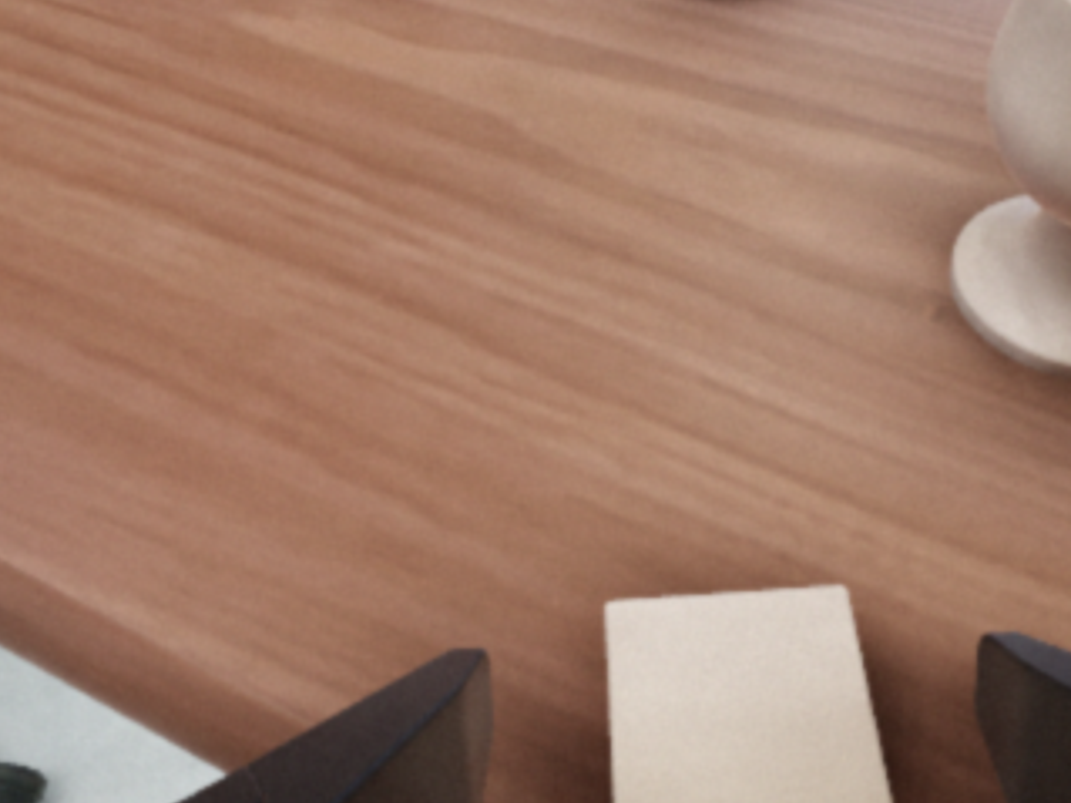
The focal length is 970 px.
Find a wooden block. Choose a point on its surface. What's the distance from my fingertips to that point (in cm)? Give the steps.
Where the fingertips would meet: pixel (734, 689), depth ~ 10.9 cm
Wooden block: pixel (730, 677), depth ~ 10.9 cm
Ahead = object depth - fingertip depth = 10.9 - 10.9 = 0.0 cm
Right of the fingertips ~ 0.0 cm
Down from the fingertips ~ -0.1 cm
Distance = sqrt(ahead**2 + right**2 + down**2) = sqrt(0.0**2 + 0.0**2 + (-0.1)**2) = 0.1 cm
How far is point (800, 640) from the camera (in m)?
0.111
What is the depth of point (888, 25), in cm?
21.5
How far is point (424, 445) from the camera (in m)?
0.148
